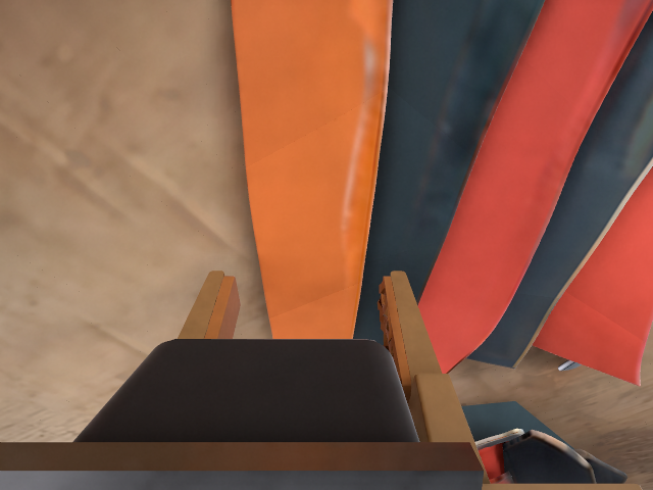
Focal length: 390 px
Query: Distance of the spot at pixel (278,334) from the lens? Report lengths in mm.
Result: 141 mm
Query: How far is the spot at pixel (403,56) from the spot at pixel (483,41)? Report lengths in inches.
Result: 0.7 in
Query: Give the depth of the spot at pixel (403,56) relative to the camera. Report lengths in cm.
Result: 8.5 cm
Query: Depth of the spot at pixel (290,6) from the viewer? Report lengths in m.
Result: 0.078 m
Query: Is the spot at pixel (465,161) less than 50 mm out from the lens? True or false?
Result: false
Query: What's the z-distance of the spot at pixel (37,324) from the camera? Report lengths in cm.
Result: 13.8 cm
